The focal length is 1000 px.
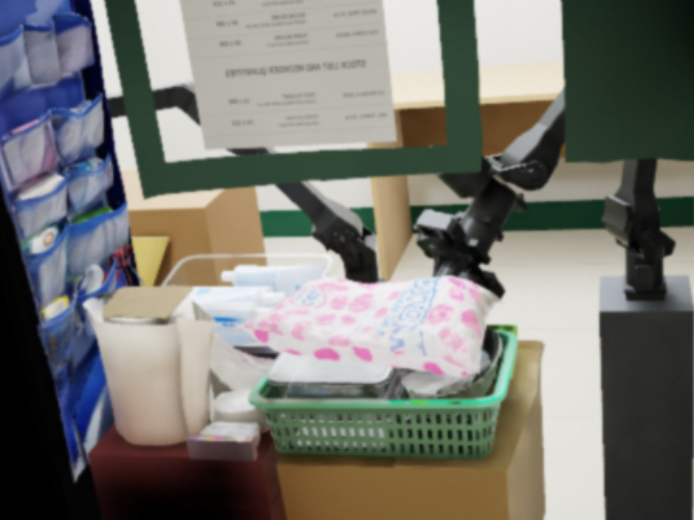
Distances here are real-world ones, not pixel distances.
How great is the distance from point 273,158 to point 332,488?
1.388 feet

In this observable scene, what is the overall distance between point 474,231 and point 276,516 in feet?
1.564

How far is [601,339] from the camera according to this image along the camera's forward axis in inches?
61.53

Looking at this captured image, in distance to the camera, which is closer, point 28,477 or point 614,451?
point 28,477

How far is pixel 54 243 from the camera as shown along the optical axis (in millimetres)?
1269

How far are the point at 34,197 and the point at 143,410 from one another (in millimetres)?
302

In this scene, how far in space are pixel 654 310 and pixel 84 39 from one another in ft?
3.023

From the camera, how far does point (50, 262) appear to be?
125.9cm

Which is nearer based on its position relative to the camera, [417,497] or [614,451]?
[417,497]

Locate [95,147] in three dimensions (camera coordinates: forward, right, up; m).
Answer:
(1.379, -0.348, 0.155)

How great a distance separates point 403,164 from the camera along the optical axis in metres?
1.052

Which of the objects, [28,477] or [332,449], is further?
[28,477]

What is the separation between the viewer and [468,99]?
100.9 cm

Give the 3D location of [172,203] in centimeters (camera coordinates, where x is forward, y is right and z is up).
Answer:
(259.9, -45.3, 14.7)

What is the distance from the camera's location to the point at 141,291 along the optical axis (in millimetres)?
1330

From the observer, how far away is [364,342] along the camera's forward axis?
119.1 cm

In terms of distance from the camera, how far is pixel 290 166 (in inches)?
42.64
